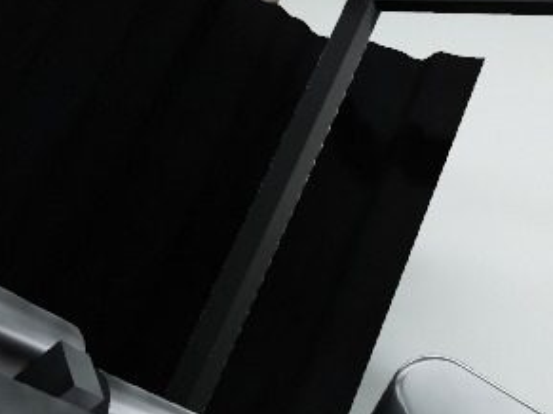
Q1. distance from camera to point (12, 253)? (in feet) Digits only.
A1. 4.9

Q2. Point (29, 219) is how far from the camera? (in feet) Digits only.
A2. 5.0

Q3. Would you say point (428, 130) sits under 10 feet away from the camera? (yes/no)
A3. Yes

Q4. From this vantage point, how far off is point (512, 4)? (in feet) Digits only.
A4. 5.1

Q5. Need depth of point (173, 196) from the camera. (in feet) Digits only.
A5. 5.9

Q6. Give an estimate of the distance between point (428, 130) and point (29, 219). (in feet) Digits only.
A6. 2.9

